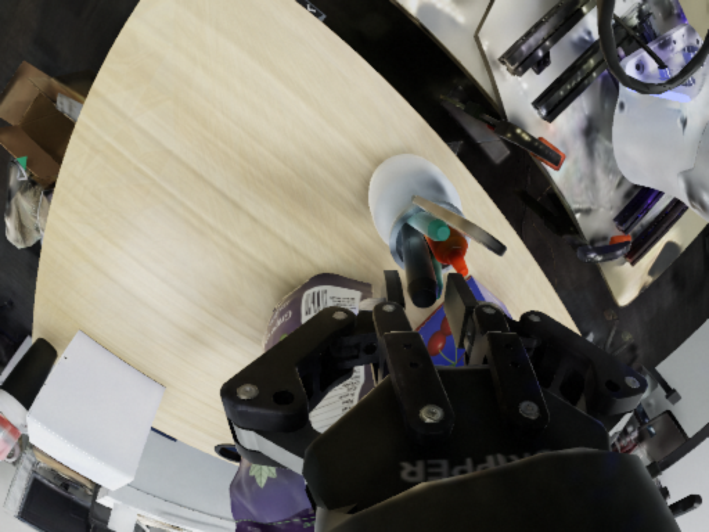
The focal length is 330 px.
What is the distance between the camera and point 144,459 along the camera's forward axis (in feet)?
2.109

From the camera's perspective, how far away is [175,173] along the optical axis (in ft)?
0.866

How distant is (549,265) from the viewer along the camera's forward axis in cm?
139.0

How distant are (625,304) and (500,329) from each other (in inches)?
22.93

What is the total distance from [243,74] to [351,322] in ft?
0.717

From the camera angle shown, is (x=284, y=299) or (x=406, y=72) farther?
(x=406, y=72)

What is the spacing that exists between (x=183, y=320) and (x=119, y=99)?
256mm

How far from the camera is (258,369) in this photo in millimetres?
89

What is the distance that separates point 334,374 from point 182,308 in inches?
11.75

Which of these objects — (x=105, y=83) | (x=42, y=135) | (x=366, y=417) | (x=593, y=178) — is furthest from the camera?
(x=42, y=135)

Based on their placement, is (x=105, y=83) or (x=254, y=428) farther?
(x=105, y=83)

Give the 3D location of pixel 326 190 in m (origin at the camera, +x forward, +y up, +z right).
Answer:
(0.282, 0.065, -0.024)

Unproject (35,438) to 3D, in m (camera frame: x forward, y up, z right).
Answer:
(0.276, -0.249, -0.462)

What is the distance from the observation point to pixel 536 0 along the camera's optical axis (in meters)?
0.220

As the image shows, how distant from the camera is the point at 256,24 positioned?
0.201 meters

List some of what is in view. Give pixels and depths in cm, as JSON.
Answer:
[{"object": "white cube box", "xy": [83, 424], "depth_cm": 29.6}, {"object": "black marker", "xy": [423, 297], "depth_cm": 16.9}, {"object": "flat stick", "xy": [431, 208], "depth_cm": 15.8}]

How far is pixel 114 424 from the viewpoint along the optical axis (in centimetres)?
33.2

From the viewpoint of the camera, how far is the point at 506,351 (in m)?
0.091
